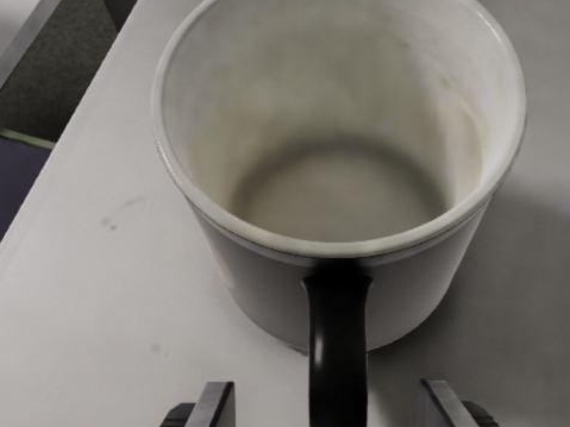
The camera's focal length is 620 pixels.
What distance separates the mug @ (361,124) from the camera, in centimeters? 23.0 centimeters
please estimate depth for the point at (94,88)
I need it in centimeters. 27.3 centimeters
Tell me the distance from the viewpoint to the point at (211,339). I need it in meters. 0.217 meters
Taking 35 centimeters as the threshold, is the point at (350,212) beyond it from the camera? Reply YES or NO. NO
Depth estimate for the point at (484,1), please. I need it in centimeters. 28.1 centimeters
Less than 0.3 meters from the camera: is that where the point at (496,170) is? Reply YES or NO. YES
